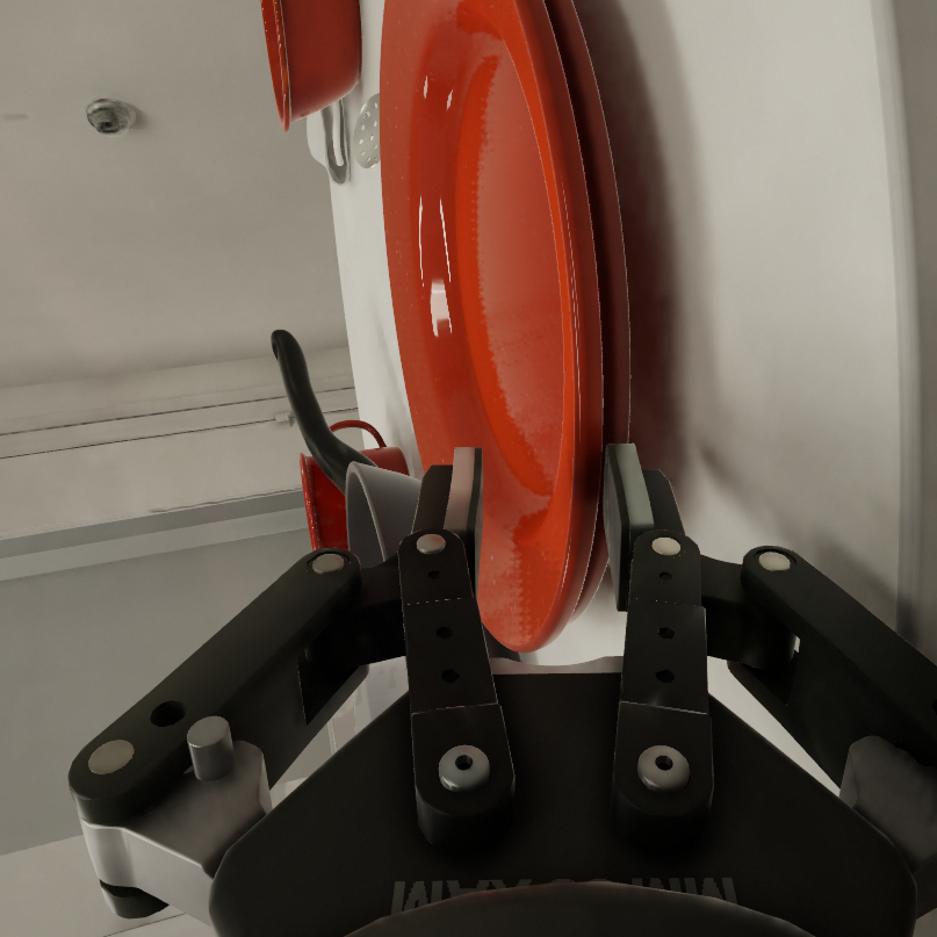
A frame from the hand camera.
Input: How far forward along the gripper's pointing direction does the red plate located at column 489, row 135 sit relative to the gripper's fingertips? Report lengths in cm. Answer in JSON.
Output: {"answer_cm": 13.9}
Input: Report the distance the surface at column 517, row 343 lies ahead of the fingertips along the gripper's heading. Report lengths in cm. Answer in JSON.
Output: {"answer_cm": 10.3}
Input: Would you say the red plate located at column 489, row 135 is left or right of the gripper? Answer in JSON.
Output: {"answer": "left"}
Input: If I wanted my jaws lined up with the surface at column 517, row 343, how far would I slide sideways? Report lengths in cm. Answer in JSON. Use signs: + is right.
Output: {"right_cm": -0.6}
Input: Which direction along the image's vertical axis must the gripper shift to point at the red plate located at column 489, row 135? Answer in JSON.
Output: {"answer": "up"}
